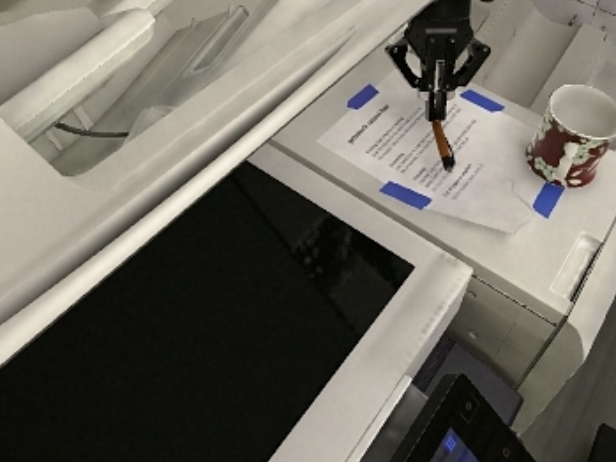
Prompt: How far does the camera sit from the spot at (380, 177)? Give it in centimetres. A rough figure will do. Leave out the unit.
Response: 76

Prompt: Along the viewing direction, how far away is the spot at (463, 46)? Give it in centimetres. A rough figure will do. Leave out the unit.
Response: 72

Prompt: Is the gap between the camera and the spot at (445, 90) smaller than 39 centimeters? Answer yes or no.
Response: no

